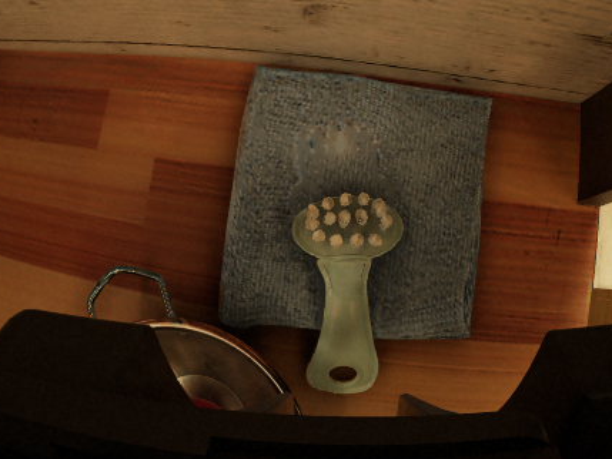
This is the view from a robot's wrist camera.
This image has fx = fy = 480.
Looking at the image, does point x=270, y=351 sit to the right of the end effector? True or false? False.
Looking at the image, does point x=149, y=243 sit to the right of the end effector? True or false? False.
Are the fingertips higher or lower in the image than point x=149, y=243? The fingertips are lower in the image.
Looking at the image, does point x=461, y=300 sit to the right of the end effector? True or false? True.
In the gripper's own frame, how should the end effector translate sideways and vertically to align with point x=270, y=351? Go 3.1 cm left and 1.3 cm down.
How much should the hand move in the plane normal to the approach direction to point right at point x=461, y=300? Move 4.4 cm right and 1.2 cm up.
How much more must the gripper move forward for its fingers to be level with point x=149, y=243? Close to 6.0 cm.
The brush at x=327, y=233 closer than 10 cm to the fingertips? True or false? True.
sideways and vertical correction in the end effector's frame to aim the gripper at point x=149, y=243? Move 8.5 cm left and 2.4 cm up.
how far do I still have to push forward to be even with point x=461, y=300 4.1 cm forward.
